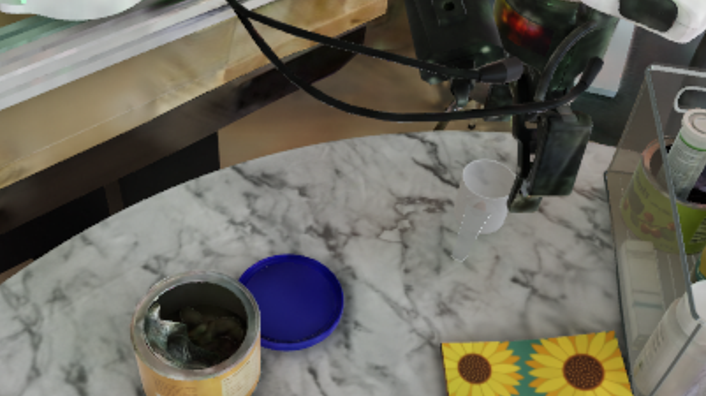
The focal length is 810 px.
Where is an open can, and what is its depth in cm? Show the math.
Position in the image: (203, 338)
Edges: (134, 348), (260, 344)
Apparent size = sqrt((260 - 134)^2 + (348 - 344)^2) = 126 px
Real size: about 8.1 cm
Distance = focal length * real size / apparent size = 810 * 8.1 / 126 = 52.1 cm
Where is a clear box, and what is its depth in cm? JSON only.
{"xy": [682, 358], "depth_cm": 53.0}
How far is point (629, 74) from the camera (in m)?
1.350
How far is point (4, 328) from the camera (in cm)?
60.1
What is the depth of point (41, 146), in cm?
76.5
